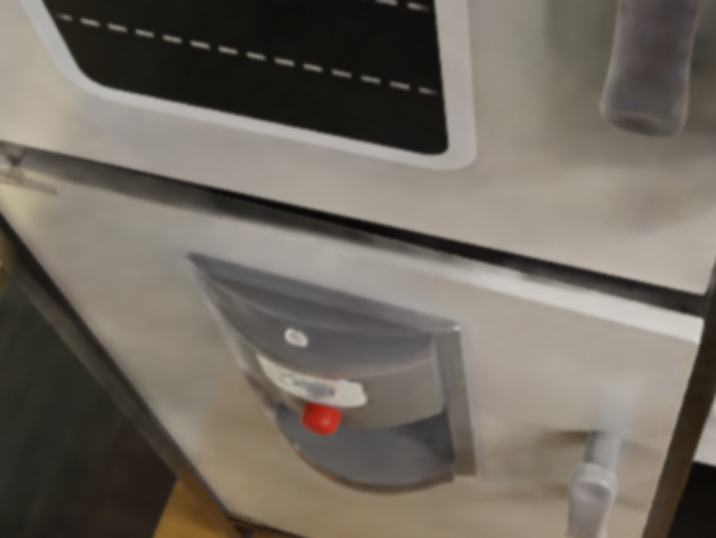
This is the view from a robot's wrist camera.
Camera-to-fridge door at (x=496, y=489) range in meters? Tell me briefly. Around 0.648 m.
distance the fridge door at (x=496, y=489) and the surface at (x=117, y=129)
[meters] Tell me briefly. About 0.314 m apart.
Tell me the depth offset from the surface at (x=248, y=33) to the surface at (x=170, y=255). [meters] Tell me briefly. Around 0.160 m deeper.
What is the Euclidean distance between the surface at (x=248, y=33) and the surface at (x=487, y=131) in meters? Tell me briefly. About 0.071 m.
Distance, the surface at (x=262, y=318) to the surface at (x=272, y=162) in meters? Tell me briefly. 0.095 m
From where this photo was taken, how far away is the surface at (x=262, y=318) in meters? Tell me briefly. The camera is 0.486 m from the surface at (x=262, y=318).
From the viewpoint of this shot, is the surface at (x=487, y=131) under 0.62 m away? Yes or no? Yes.
